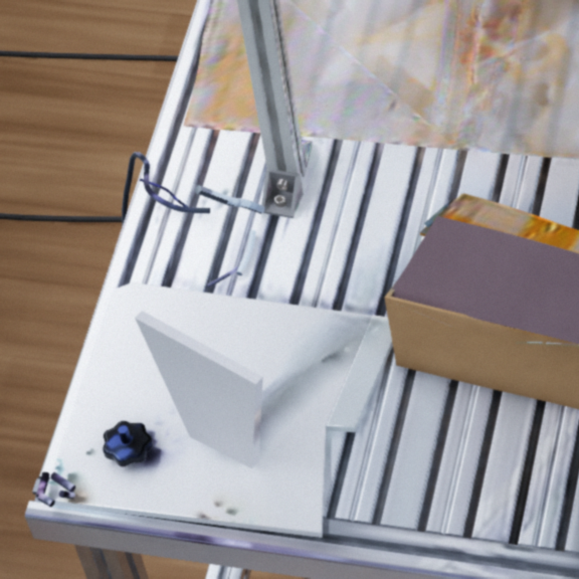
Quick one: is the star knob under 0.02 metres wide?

Nope.

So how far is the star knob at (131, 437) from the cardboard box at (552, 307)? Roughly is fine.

0.4 metres

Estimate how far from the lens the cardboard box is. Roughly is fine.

Roughly 2.0 metres from the viewpoint.

